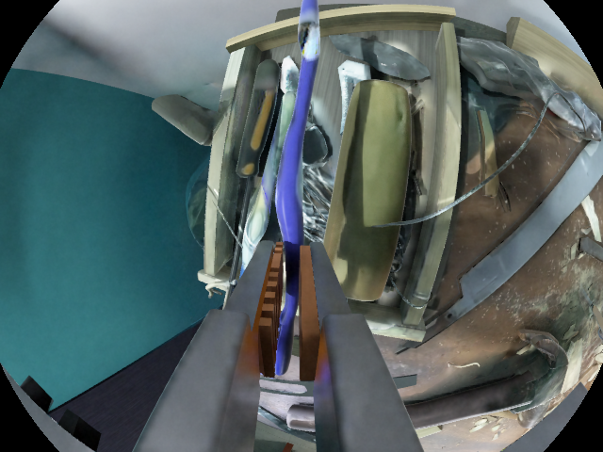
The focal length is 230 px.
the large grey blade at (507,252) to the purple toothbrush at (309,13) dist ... 0.178 metres
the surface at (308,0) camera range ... 0.064 metres
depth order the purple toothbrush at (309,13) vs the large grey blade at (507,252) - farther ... The large grey blade
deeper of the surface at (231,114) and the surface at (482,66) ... The surface at (231,114)
